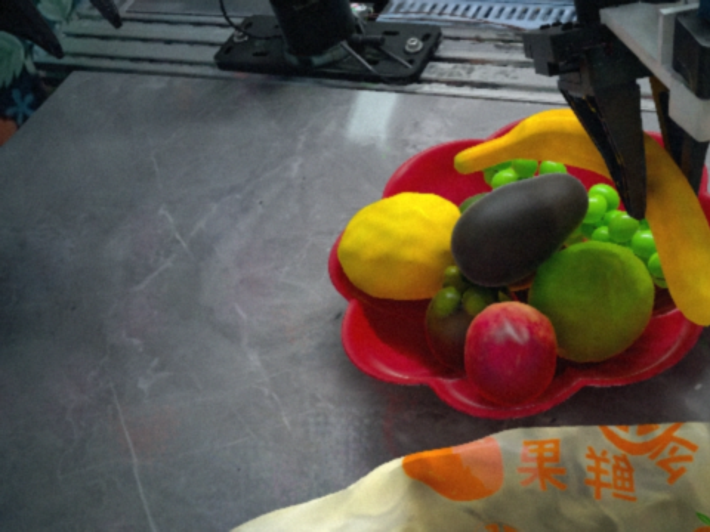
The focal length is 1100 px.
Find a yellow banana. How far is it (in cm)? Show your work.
Pixel: (692, 262)
Endpoints: (652, 236), (705, 218)
Apparent span = √((705 - 652)² + (236 - 218)²) = 56 px
Real span ≈ 2.7 cm
Distance = focal length · real span / apparent span = 1100 · 2.7 / 56 = 53.0 cm
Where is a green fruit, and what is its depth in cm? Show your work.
Pixel: (586, 308)
Endpoints: (566, 248), (624, 351)
Apparent span = √((624 - 566)² + (351 - 248)²) = 118 px
Real span ≈ 6.8 cm
Distance = focal length · real span / apparent span = 1100 · 6.8 / 118 = 63.4 cm
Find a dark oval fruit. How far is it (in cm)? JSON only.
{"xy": [555, 207], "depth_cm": 63.5}
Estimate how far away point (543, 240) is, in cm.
63.0
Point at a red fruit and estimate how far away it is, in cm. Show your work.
Pixel: (497, 359)
Endpoints: (482, 394), (538, 310)
Apparent span = √((538 - 482)² + (394 - 310)²) = 101 px
Real span ≈ 5.6 cm
Distance = focal length · real span / apparent span = 1100 · 5.6 / 101 = 61.0 cm
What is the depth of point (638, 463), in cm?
51.5
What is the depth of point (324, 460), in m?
0.65
